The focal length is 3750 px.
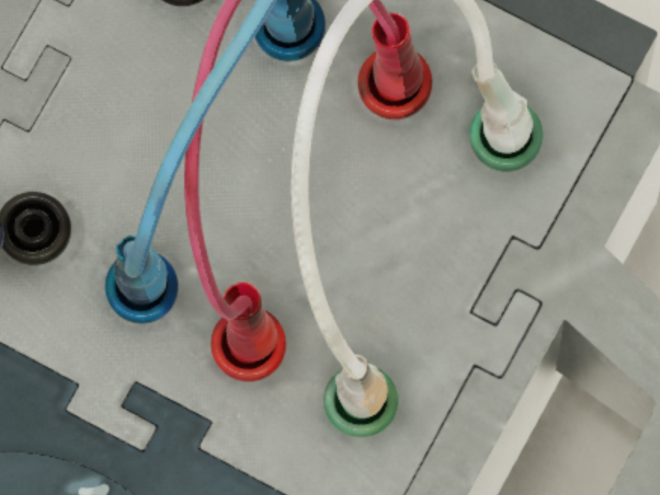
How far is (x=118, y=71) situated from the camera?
703 millimetres

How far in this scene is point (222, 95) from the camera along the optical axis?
2.301ft

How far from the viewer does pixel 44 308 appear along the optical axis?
69.3cm

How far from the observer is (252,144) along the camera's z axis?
69.9cm

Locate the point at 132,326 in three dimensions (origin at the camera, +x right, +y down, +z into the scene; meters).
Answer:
(-0.037, 0.015, 0.692)

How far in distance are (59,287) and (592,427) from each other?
0.134 metres

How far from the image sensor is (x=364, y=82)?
69.8 cm

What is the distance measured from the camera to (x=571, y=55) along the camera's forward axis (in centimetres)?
70.1

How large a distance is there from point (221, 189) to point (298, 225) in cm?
9.2

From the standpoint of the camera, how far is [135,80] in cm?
70.3

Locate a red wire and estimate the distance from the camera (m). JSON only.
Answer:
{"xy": [194, 224], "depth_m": 0.619}

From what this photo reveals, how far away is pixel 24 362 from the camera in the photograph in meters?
0.691

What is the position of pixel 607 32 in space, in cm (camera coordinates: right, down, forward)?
(5.2, -4.0, 70.2)

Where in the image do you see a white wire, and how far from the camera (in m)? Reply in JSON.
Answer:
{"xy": [302, 127], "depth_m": 0.605}

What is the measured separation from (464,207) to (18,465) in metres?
0.095
